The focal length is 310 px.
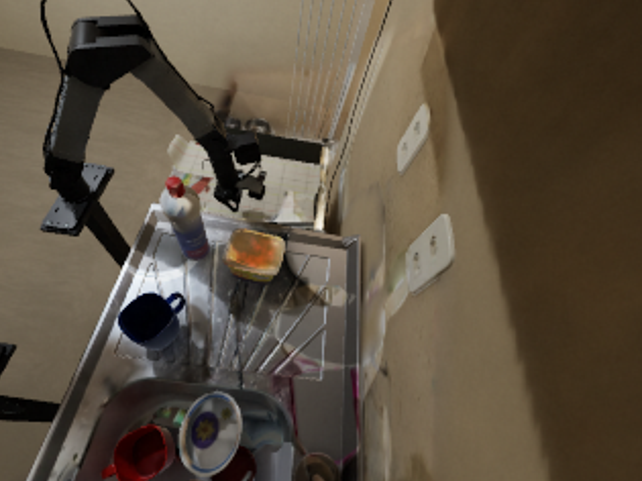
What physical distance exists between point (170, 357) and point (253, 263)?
24.8cm

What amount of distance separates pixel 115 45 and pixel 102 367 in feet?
1.832

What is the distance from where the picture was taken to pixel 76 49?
0.458 metres

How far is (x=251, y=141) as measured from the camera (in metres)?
0.748

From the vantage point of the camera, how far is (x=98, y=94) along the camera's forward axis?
0.534 m

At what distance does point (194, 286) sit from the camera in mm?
680

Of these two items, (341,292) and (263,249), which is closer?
(263,249)

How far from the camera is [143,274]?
670mm

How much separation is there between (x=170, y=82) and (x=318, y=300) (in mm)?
530

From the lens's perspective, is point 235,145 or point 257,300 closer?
point 257,300

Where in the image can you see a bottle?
(196, 239)

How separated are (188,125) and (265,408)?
643 mm

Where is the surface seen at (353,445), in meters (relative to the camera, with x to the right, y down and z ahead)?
(0.054, 0.376, 0.556)

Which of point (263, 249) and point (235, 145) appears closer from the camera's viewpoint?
point (263, 249)

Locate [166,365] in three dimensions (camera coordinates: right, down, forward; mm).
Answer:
(-309, 249, 583)

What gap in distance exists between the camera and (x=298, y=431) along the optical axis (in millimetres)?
570

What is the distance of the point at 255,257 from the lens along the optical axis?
2.160ft

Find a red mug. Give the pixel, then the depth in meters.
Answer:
(131, 449), 0.599 meters

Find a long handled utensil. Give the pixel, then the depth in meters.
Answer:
(318, 473), 0.484 meters

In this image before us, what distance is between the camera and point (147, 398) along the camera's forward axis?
0.648 metres
